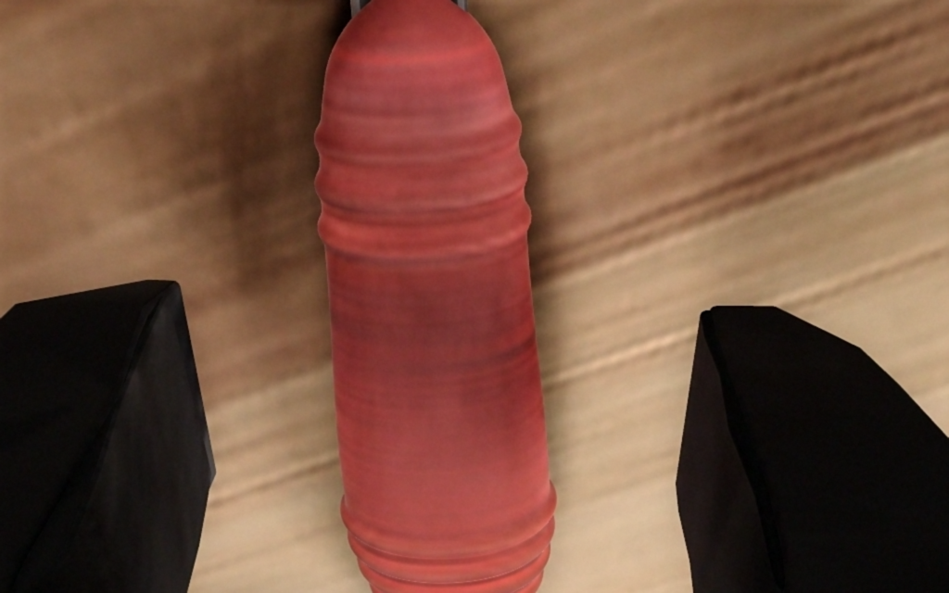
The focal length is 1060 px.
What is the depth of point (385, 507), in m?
0.10
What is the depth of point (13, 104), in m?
0.10
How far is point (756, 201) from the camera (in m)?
0.10
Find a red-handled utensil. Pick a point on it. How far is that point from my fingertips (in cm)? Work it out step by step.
Where the fingertips would meet: pixel (441, 387), depth ≈ 9.6 cm
Red-handled utensil: pixel (461, 449), depth ≈ 9.9 cm
Ahead = object depth - fingertip depth = 9.9 - 9.6 = 0.3 cm
Right of the fingertips ≈ 0.2 cm
Down from the fingertips ≈ 0.6 cm
Straight-line distance = √(ahead² + right² + down²) = √(0.3² + 0.2² + 0.6²) = 0.7 cm
